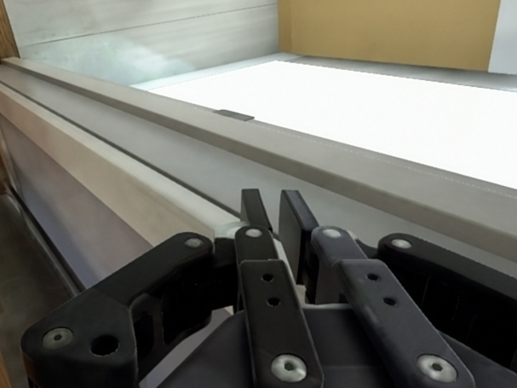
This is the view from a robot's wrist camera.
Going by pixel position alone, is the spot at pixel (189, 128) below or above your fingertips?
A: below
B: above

B

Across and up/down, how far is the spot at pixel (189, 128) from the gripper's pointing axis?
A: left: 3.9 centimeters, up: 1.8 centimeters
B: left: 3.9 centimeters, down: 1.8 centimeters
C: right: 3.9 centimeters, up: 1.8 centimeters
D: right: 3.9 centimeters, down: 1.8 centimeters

B

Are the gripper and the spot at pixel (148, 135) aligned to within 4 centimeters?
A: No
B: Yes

A

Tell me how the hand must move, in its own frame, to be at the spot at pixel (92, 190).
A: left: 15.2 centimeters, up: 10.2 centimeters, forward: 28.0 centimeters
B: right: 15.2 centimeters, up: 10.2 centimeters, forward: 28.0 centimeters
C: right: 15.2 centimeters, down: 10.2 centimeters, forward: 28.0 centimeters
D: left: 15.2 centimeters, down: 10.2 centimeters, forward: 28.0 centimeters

D

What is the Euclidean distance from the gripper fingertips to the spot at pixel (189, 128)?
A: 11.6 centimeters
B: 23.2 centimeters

B

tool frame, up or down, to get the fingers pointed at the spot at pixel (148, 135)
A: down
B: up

A

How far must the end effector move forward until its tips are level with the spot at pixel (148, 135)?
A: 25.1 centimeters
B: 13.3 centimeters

A

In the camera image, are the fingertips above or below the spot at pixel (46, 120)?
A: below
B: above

A

